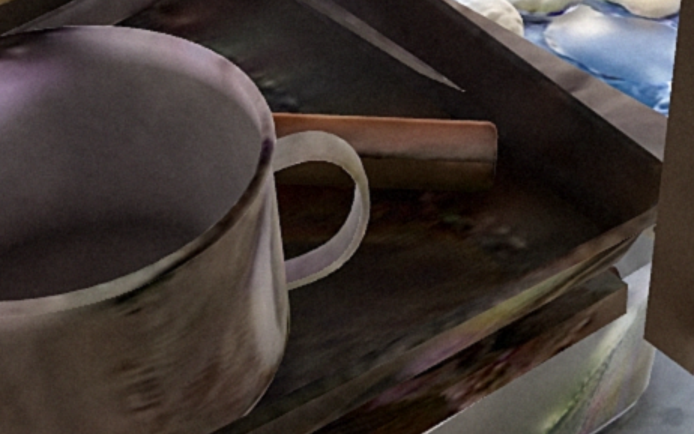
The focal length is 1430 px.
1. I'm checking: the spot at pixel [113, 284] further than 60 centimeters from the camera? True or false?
false
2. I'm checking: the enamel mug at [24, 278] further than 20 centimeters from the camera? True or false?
true
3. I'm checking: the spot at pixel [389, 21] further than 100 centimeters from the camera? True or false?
false
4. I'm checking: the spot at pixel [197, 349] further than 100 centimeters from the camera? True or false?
false
